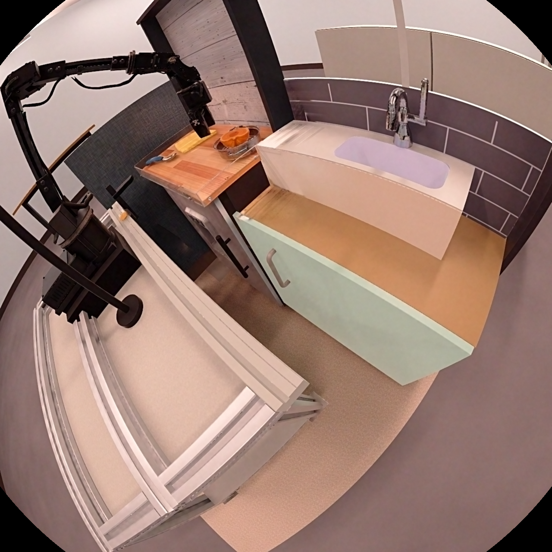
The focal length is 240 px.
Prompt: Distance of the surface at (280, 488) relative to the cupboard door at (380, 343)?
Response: 528 millimeters

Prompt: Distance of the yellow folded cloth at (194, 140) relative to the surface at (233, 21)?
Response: 355 millimeters

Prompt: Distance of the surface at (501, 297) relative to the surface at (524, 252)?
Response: 298 millimeters

